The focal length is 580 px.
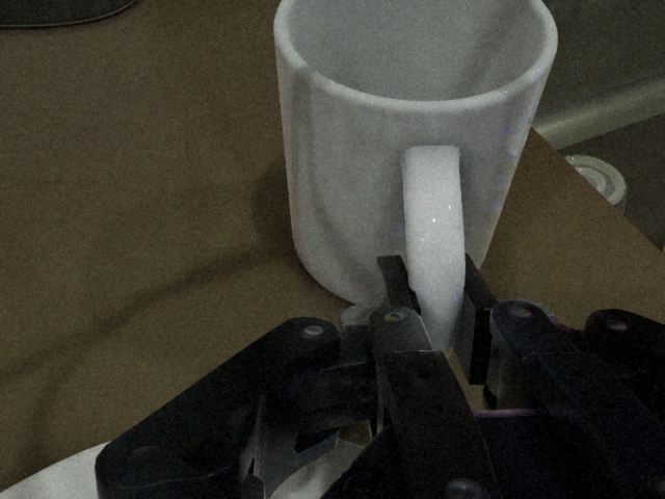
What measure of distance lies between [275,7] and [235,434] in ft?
1.058

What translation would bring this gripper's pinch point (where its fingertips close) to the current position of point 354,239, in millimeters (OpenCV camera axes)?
(-19, -14, 15)

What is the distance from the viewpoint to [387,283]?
14.9 cm

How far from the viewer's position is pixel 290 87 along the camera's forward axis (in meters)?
0.163

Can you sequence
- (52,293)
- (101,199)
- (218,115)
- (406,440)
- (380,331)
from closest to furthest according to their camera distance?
(406,440) → (380,331) → (52,293) → (101,199) → (218,115)

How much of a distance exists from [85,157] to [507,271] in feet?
0.648

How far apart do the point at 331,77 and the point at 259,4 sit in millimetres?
172

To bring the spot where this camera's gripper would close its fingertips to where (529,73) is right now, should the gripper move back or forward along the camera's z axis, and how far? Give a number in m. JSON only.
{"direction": "back", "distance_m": 0.023}

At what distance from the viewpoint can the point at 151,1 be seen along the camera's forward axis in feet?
1.180

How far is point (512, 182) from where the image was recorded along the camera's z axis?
266mm

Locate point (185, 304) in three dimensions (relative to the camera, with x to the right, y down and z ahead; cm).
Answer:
(-5.6, 2.1, 22.2)

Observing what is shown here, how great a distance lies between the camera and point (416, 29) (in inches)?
8.31

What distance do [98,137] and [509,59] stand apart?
0.636 feet

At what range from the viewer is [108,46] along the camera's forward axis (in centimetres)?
32.9

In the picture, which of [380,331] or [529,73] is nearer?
[380,331]

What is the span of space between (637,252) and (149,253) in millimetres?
203

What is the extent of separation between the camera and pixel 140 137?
281mm

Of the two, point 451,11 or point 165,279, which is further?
point 165,279

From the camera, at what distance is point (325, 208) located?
0.613ft

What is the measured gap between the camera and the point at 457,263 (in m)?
0.143

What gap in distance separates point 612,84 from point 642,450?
65.7 centimetres

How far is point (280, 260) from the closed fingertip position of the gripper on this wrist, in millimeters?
78

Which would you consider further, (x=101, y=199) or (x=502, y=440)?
(x=101, y=199)

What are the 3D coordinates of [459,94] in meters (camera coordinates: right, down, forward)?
(0.049, -0.060, 0.223)

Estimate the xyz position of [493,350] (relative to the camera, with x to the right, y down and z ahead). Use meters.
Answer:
(0.037, 0.023, 0.133)

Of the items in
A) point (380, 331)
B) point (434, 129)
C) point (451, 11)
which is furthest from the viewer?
point (451, 11)

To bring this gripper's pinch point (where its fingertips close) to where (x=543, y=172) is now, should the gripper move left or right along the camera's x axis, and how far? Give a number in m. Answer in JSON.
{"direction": "right", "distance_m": 0.073}
